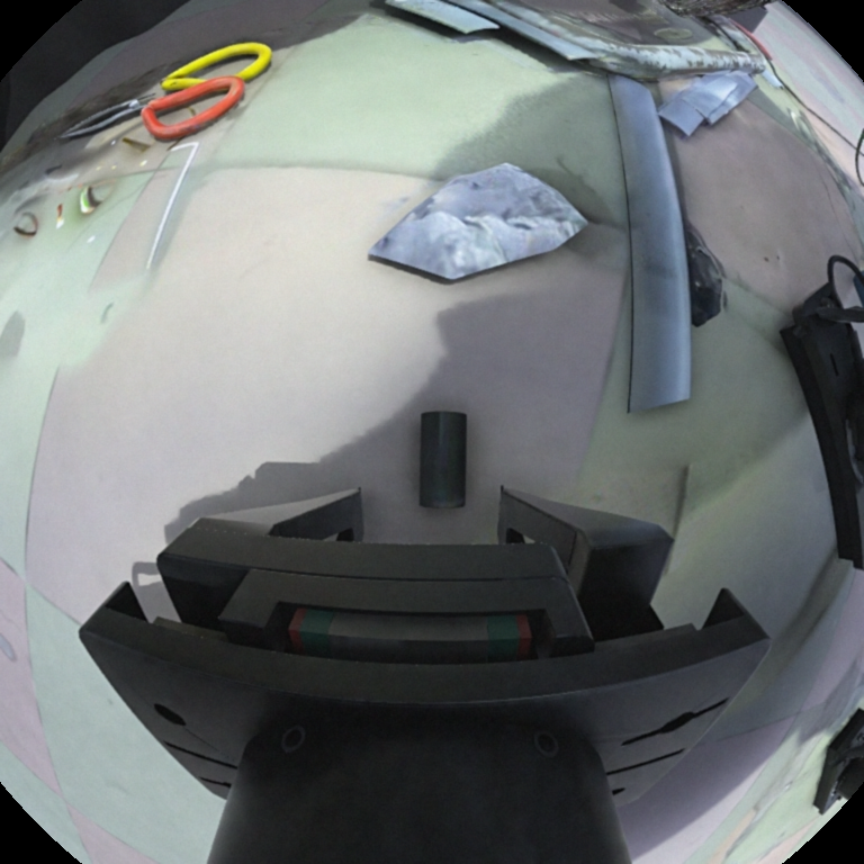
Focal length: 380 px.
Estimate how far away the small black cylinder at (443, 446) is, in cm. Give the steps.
Real span ~ 3.6 cm
Endpoints: (442, 508), (444, 410)
Apparent span = sqrt((444 - 442)**2 + (508 - 410)**2) = 98 px
Distance from the camera = focal length * real span / apparent span = 380 * 3.6 / 98 = 14.0 cm
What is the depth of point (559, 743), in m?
0.03
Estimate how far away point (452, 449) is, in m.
0.14
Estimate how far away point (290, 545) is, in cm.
5.6
